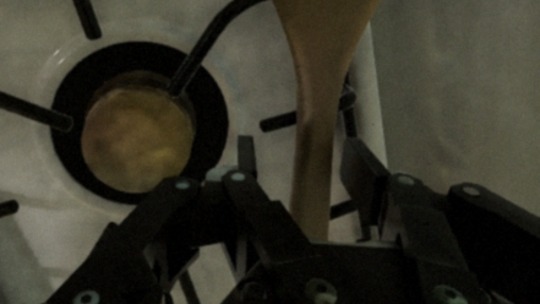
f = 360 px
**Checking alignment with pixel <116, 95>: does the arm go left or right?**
left

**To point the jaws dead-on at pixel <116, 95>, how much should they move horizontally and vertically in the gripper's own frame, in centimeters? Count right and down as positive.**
[-9.0, -2.3]

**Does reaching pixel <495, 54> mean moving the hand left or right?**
right

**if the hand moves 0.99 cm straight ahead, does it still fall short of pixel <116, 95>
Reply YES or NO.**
YES.

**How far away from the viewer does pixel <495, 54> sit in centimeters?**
18.1

